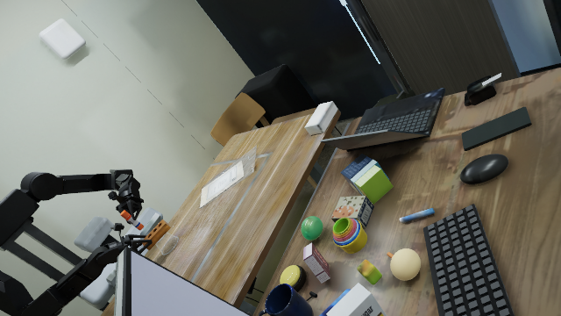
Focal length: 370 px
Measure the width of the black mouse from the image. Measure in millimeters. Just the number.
60
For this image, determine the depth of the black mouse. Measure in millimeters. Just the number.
874
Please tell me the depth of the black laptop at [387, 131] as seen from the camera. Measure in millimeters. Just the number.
991
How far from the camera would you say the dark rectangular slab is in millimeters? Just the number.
960
